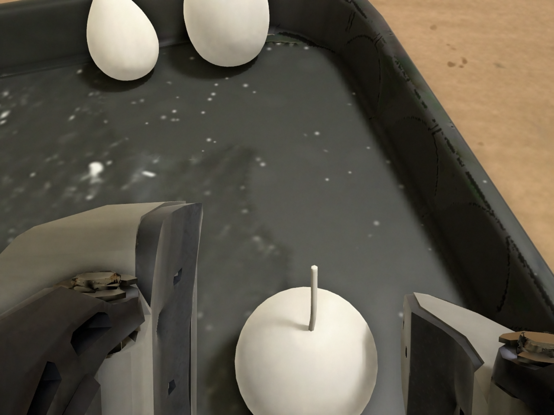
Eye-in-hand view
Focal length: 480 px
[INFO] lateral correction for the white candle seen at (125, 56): left
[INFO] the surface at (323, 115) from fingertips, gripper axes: 0.5 in right, 1.9 in up, 3.0 in forward
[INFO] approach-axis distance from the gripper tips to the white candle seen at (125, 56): 2.9 in
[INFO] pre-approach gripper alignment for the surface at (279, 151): 0.2 in left, 1.4 in up
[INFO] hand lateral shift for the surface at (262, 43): 0.4 in left
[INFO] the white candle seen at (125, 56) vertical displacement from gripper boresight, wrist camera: 2.7 in up
